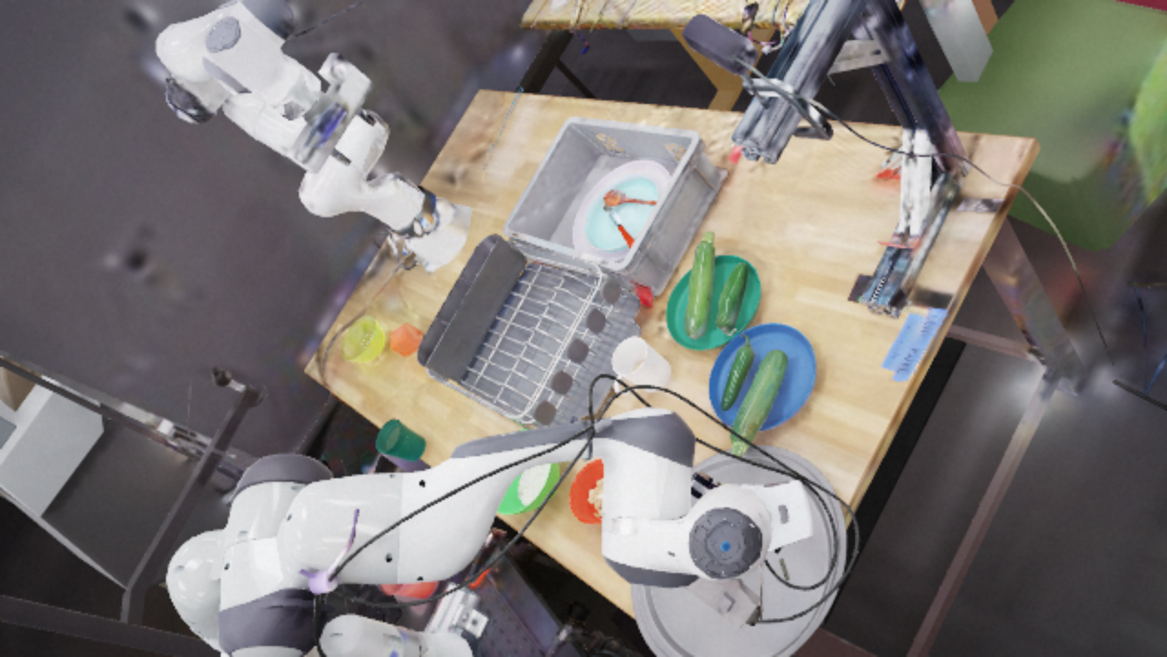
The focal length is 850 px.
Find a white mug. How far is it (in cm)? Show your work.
Location: (640, 351)
Edge pixels: (612, 358), (668, 364)
Size in the image = sqrt((668 - 612)**2 + (364 - 358)**2) = 56 px
Actual size ~ 9.7 cm
Depth = focal length * actual size / size in the image = 850 * 9.7 / 56 = 147.2 cm
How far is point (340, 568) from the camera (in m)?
0.80
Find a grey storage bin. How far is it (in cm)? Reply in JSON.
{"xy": [578, 152], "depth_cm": 184.8}
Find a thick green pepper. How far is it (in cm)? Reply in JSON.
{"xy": [732, 292], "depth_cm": 143.0}
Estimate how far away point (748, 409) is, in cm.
127.9
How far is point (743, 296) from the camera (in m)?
1.44
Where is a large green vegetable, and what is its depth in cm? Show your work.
Location: (702, 287)
Edge pixels: (693, 339), (708, 232)
Size in the image = sqrt((708 - 693)**2 + (339 - 232)**2) = 108 px
Actual size ~ 19.7 cm
Depth = focal length * actual size / size in the image = 850 * 19.7 / 108 = 155.0 cm
